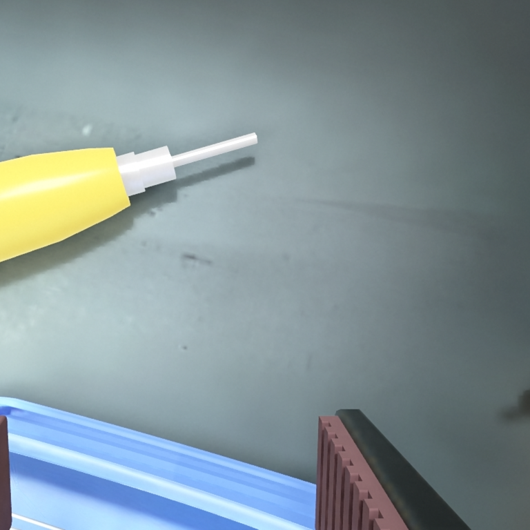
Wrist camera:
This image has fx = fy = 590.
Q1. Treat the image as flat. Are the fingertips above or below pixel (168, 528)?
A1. above

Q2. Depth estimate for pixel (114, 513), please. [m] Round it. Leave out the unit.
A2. 0.15

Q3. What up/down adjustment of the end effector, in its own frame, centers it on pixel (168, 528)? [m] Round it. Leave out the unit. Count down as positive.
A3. 0.04

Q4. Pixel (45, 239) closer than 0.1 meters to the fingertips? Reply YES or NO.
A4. YES

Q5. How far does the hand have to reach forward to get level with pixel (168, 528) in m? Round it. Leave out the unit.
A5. 0.04

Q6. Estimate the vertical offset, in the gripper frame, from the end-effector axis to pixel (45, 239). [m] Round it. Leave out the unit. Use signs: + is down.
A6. -0.03

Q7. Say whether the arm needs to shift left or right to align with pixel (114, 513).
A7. left

